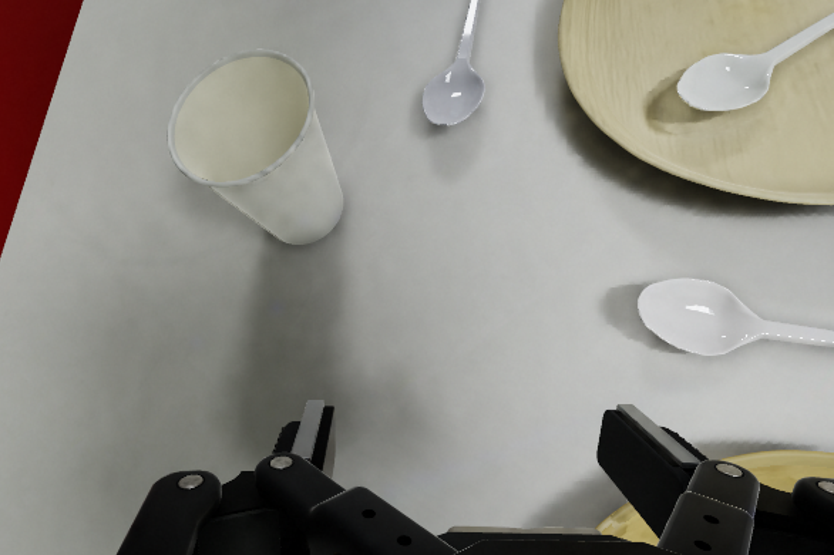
Let me know the depth of the white spoon at pixel column 683, row 322. Report lengths in cm.
24.3 cm
In this picture, how far from the camera is the white cup at pixel column 232, row 101? Report lengths in cm.
26.5 cm
lateral offset of the white spoon at pixel column 683, row 322 from the gripper fingers? Report lengths in cm.
12.5 cm to the right
How far do the arm's fingertips sit from the spot at pixel column 288, row 209? Report lengths in cm.
15.3 cm
Are my fingertips within 12 cm of the spot at pixel column 702, row 103? Return a boolean.
false
Which way should the end effector shift to line up with the white cup at pixel column 232, row 101, left or right?
left
